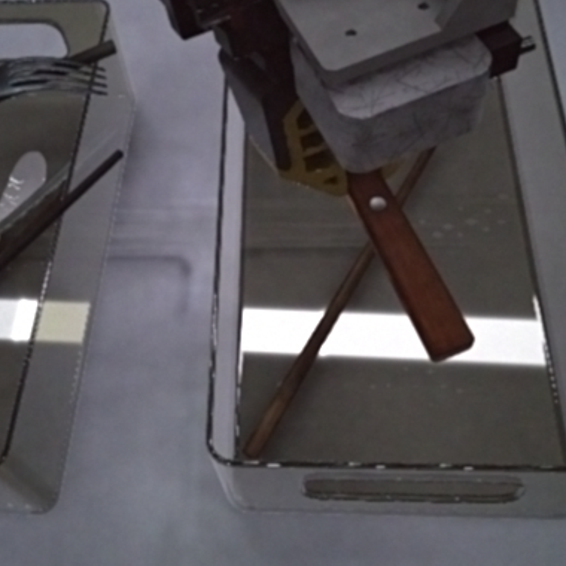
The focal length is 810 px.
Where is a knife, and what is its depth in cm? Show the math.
Position in the image: (443, 334)
Edges: (384, 272), (425, 250)
Apparent span = √((425 − 384)² + (272 − 250)²) = 47 px
True span ≈ 1.7 cm
Distance = focal length × true span ÷ apparent span = 810 × 1.7 ÷ 47 = 29.3 cm
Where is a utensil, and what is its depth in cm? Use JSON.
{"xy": [30, 170], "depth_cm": 46.5}
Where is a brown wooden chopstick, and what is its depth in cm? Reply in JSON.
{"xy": [276, 414], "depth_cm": 37.4}
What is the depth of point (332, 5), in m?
0.212
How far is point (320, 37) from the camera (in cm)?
20.6
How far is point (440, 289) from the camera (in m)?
0.288
